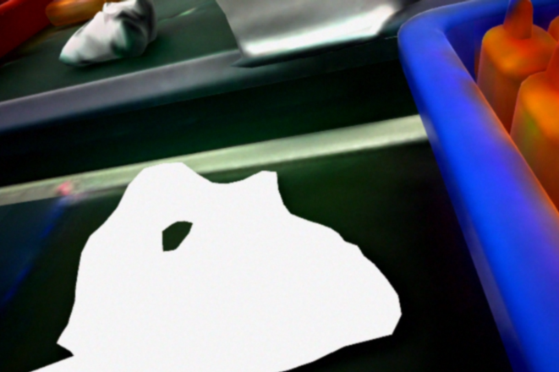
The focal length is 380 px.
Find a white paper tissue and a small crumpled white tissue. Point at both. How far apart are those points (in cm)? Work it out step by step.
White paper tissue: at (231, 275), depth: about 18.8 cm
Small crumpled white tissue: at (119, 35), depth: about 26.7 cm
Offset across the image: about 17.7 cm
Depth offset = 26.7 - 18.8 = 7.9 cm
Straight-line distance = sqrt(offset across the image^2 + depth offset^2) = sqrt(17.7^2 + 7.9^2) = 19.4 cm
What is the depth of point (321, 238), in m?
0.190
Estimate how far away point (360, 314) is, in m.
0.151
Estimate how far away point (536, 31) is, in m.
0.146
